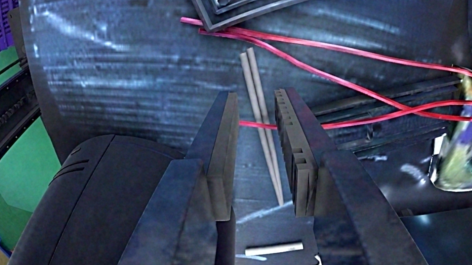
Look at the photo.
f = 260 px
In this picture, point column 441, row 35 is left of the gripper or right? right
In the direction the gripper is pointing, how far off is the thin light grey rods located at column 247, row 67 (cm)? approx. 1.1 cm
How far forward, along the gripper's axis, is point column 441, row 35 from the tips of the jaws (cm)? approx. 1.2 cm
